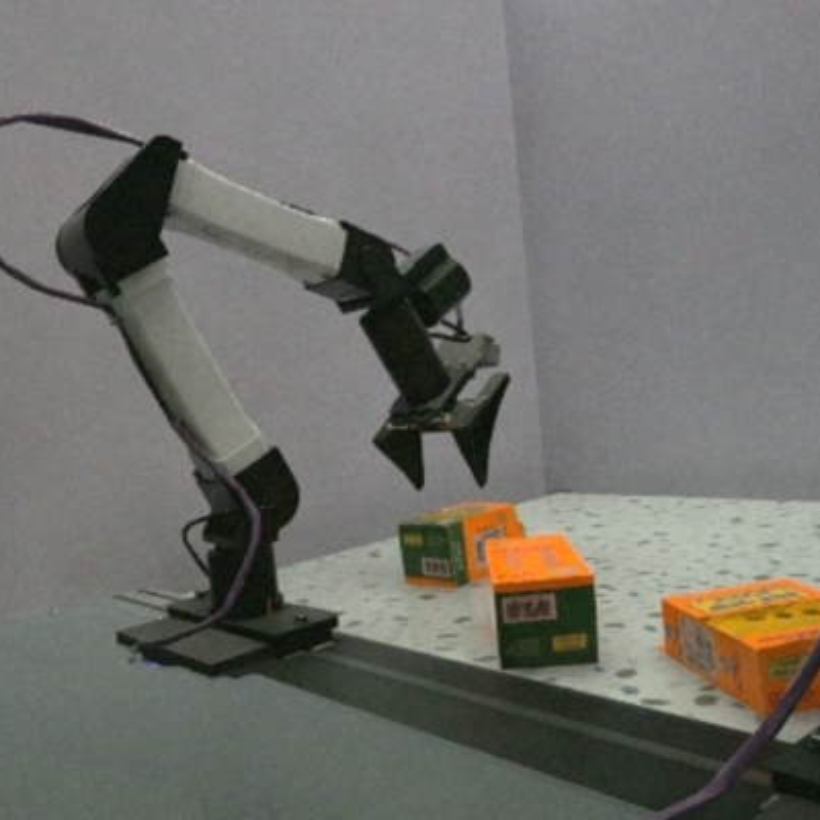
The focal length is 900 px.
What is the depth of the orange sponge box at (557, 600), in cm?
64.5
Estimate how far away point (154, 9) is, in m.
1.118
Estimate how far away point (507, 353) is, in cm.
150.7
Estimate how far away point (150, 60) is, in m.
1.112
